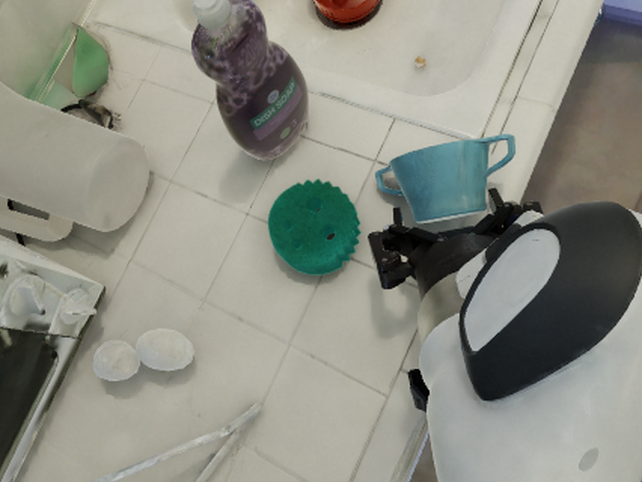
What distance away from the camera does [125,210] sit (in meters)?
0.628

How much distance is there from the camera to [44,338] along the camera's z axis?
54.8 centimetres

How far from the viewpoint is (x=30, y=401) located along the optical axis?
1.848 ft

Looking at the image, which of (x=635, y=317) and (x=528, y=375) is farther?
(x=528, y=375)

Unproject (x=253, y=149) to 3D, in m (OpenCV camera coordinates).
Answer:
(-0.074, -0.100, 0.587)

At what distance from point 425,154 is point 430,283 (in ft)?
0.497

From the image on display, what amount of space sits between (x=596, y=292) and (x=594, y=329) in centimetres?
1.5

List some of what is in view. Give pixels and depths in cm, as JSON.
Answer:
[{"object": "white ovoid", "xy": [155, 356], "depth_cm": 53.6}, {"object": "white container", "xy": [55, 157], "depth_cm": 55.8}, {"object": "green round scrubber", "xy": [296, 237], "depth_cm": 56.6}, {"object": "green curved sheet", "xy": [91, 51], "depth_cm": 70.4}, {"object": "purple dish soap bottle", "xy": [262, 103], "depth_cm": 52.6}]

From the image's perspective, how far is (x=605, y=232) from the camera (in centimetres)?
24.3

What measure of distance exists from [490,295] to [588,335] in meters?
0.056

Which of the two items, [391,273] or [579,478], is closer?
[579,478]

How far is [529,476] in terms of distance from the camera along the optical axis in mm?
242

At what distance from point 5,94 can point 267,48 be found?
348 mm

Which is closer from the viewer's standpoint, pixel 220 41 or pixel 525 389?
pixel 525 389

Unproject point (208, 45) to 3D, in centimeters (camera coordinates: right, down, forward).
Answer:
(-9.2, -16.0, 43.6)

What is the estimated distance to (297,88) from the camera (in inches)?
22.08

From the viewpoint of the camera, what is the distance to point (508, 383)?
0.260 meters

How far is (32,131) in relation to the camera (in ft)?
1.875
